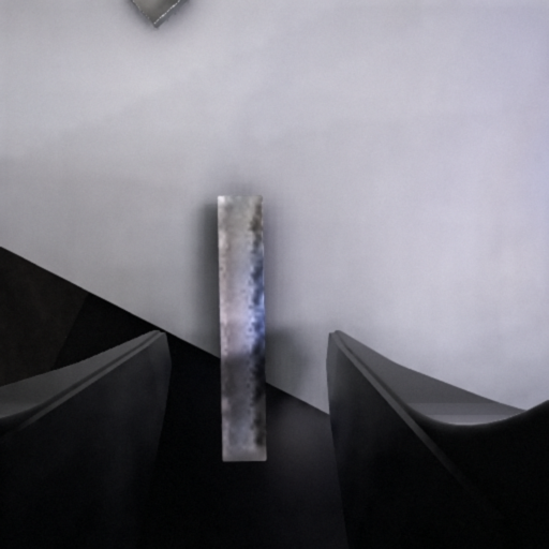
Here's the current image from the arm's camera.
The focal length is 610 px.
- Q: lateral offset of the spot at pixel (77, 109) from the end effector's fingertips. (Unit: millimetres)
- From here, 42 mm left.
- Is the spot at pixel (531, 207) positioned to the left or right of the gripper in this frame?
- The spot at pixel (531, 207)? right.
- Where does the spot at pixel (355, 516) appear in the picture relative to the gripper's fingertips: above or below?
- The spot at pixel (355, 516) appears below the gripper's fingertips in the picture.
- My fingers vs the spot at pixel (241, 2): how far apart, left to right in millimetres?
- Just about 2 mm left.
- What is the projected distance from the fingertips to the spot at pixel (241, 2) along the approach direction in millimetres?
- 69 mm.
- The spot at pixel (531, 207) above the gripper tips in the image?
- Yes.
